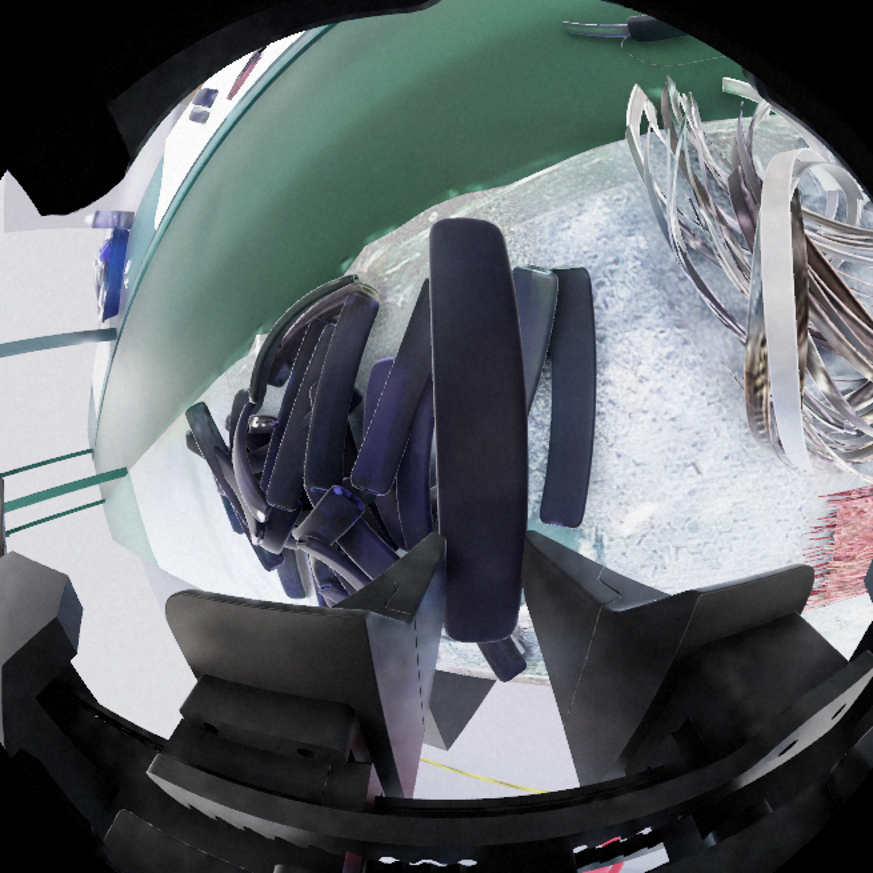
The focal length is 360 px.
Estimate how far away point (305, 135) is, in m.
0.263
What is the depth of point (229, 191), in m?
0.350
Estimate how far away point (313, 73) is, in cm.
23.8
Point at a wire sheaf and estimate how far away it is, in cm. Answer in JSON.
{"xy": [852, 513], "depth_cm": 10.9}
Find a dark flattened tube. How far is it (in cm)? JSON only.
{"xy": [563, 493], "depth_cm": 19.1}
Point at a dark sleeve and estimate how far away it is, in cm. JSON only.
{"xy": [487, 581], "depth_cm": 10.0}
